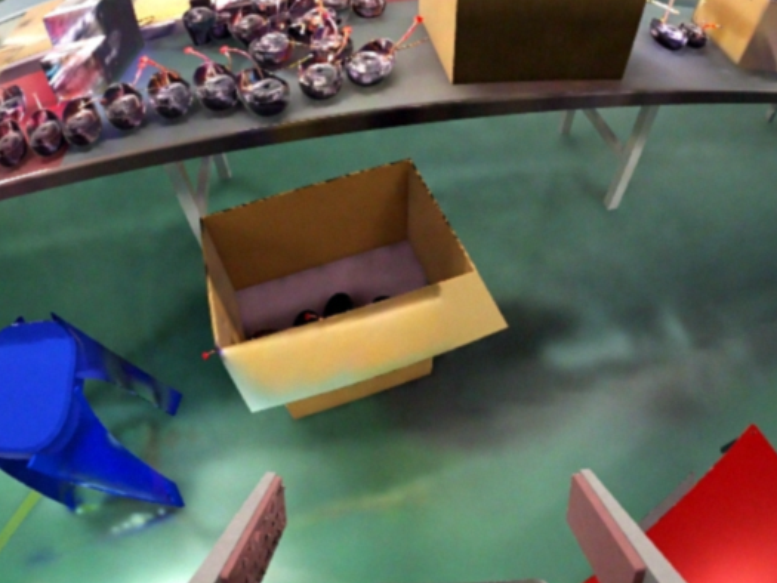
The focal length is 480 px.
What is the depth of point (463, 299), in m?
0.81
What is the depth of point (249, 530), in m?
0.11
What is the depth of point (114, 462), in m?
0.80
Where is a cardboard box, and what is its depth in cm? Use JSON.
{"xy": [336, 221], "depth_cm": 104.8}
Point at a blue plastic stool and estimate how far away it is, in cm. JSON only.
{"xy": [58, 429], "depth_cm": 65.1}
